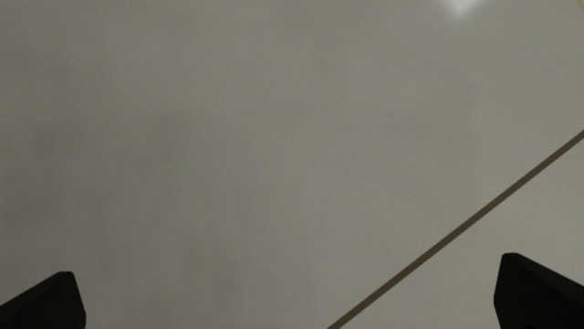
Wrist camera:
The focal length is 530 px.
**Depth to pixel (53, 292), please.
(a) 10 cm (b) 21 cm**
a

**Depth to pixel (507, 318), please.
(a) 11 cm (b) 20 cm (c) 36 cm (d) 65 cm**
a

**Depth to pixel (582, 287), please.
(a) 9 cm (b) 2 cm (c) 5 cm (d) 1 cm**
a

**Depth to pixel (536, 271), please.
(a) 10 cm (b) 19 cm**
a

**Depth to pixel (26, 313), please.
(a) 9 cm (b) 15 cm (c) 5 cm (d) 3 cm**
a

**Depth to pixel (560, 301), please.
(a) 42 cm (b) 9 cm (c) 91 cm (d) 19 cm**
b

